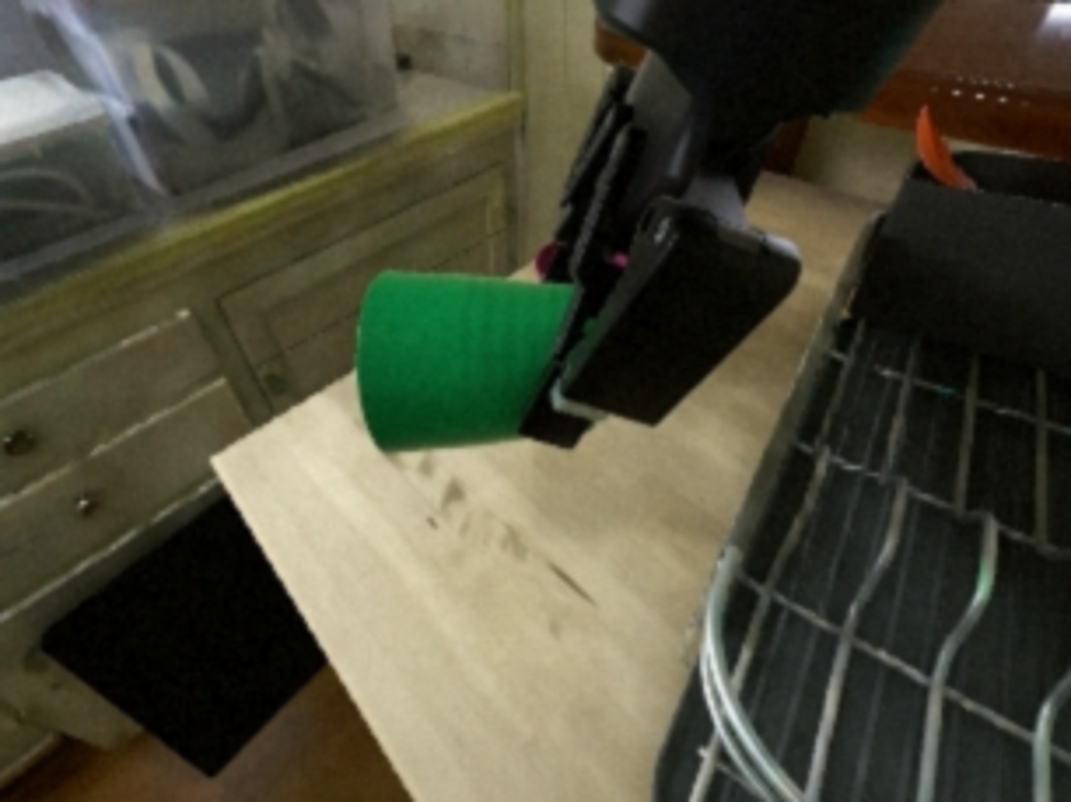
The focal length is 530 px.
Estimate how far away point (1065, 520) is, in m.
0.266
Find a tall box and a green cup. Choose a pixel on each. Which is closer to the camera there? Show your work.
Tall box: at (236, 29), depth ≈ 69.4 cm
Green cup: at (414, 337), depth ≈ 18.5 cm
Depths: 18.5 < 69.4
Closer: green cup
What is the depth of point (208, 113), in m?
0.712
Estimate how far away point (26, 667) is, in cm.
77.0
